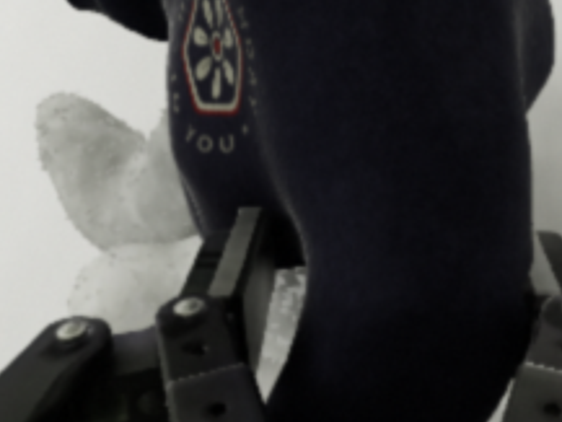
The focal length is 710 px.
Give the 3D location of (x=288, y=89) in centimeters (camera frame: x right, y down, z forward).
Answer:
(0.2, -2.3, 13.4)

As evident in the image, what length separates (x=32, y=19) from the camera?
1.840 feet

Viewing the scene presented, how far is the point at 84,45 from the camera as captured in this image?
48.3 cm

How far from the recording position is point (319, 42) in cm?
12.7

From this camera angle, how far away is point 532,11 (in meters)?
0.156

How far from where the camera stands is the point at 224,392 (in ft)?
0.336

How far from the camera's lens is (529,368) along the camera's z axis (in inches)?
3.95

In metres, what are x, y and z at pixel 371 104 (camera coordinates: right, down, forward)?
(0.017, -0.019, 0.124)

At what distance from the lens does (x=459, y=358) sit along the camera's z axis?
0.124m

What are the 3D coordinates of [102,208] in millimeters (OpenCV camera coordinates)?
(-62, -2, 269)

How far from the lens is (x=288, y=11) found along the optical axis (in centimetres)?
13.1

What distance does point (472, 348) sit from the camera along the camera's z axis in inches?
4.90
